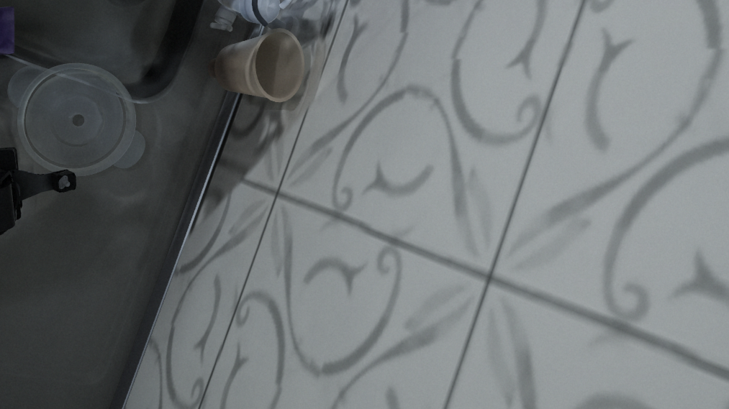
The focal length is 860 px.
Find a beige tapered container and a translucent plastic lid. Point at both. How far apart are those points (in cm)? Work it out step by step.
Beige tapered container: at (241, 70), depth: about 133.7 cm
Translucent plastic lid: at (103, 124), depth: about 150.9 cm
Gap in the image plane: about 29.2 cm
Depth gap = 150.9 - 133.7 = 17.2 cm
Total distance = sqrt(gap in the image plane^2 + depth gap^2) = sqrt(29.2^2 + 17.2^2) = 33.9 cm
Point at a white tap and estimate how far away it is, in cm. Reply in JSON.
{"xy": [265, 6], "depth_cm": 129.2}
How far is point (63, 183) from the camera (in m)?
1.201
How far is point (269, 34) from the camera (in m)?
1.332
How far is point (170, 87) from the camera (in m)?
1.591
